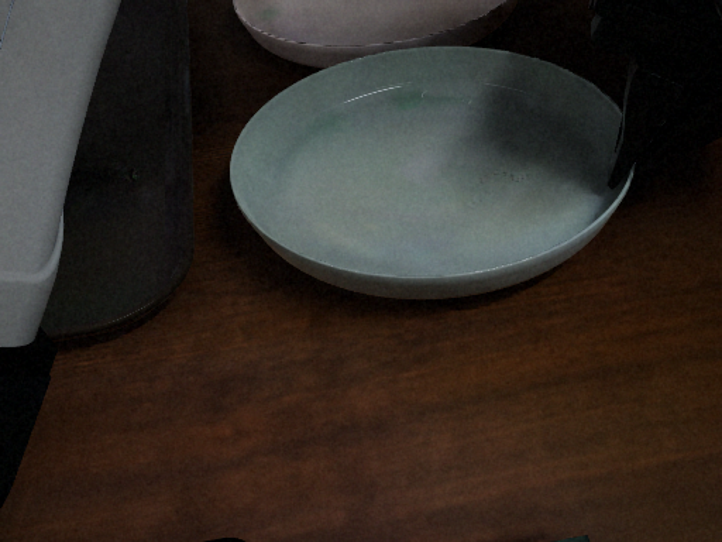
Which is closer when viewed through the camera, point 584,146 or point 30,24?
point 30,24

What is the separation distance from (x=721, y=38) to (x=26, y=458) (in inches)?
12.20

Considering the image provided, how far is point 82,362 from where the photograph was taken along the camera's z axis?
47.9 cm

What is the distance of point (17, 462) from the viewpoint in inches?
10.32

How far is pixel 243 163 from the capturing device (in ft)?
1.73

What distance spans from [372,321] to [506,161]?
0.11 m

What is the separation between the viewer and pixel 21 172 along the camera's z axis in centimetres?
23.4

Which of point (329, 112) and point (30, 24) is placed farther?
point (329, 112)

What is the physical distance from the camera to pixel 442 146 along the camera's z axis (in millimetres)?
547

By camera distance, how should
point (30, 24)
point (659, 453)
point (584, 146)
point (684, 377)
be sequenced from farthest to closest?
point (584, 146) → point (684, 377) → point (659, 453) → point (30, 24)

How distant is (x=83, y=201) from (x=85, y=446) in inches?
6.84

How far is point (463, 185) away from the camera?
0.52 m

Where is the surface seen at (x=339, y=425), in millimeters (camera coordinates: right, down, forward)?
(-8, 59, 431)

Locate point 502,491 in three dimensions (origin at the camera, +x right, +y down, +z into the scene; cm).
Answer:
(5.0, 7.8, 39.6)

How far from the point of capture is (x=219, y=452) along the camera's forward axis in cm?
42.8

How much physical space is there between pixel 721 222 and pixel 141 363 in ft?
0.86

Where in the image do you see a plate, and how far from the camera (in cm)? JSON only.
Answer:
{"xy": [411, 144], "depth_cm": 55.0}

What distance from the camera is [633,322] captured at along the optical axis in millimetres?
457
